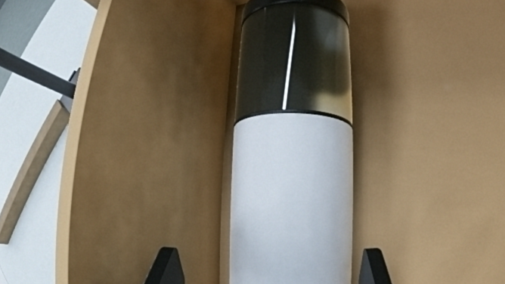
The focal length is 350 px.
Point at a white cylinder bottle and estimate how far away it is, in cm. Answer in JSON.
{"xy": [311, 208], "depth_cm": 13.6}
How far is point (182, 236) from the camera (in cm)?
16.6
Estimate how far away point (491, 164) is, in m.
0.17
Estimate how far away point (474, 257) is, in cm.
15.5
